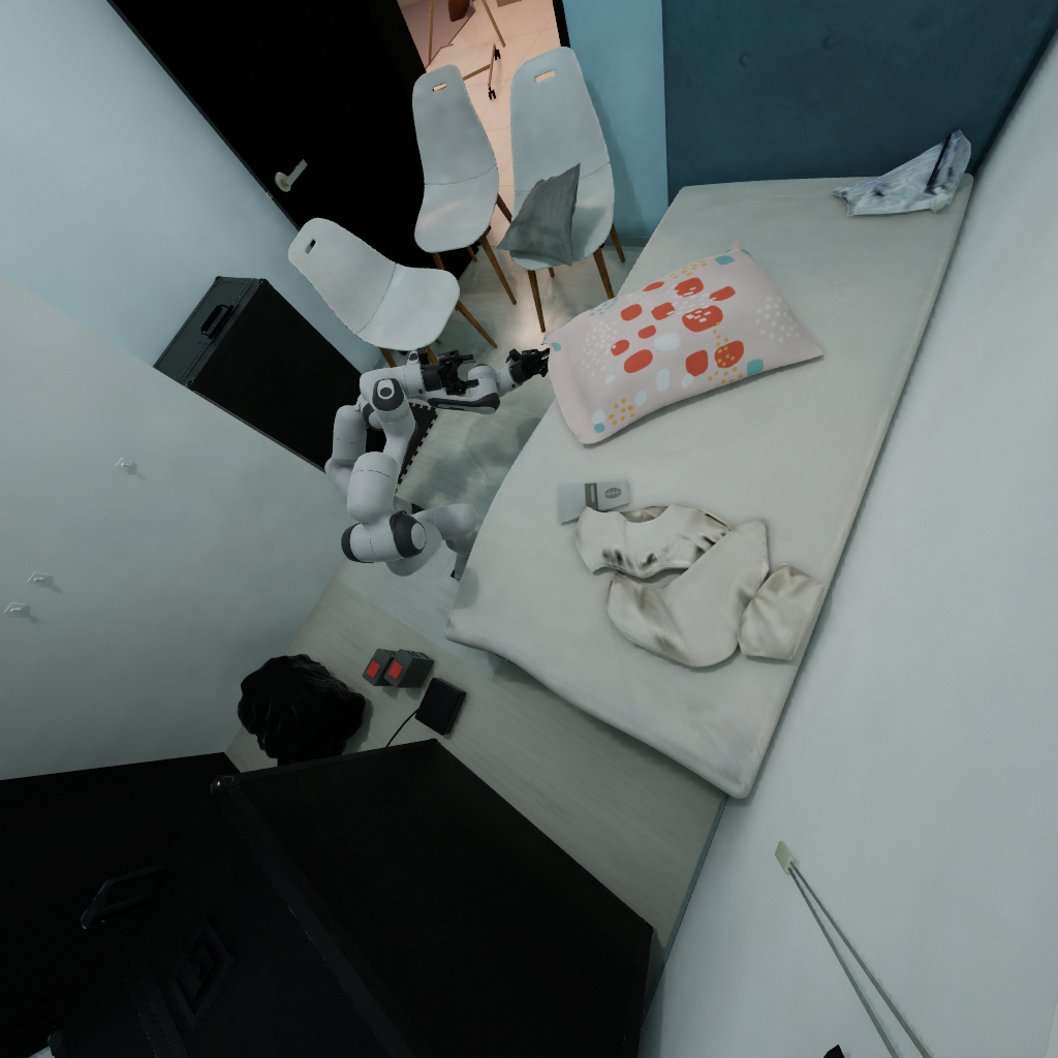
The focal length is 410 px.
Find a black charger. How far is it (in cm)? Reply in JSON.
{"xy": [442, 704], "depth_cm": 151.4}
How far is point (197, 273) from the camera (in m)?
1.625
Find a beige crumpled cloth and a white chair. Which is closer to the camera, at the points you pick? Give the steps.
Beige crumpled cloth: pixel (778, 626), depth ~ 88.3 cm
White chair: pixel (425, 302), depth ~ 183.4 cm
Compare the depths: 88.3 < 183.4
Answer: beige crumpled cloth
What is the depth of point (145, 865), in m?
1.207
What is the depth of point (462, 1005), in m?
0.645
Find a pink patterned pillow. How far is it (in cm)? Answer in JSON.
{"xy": [663, 327], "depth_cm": 113.9}
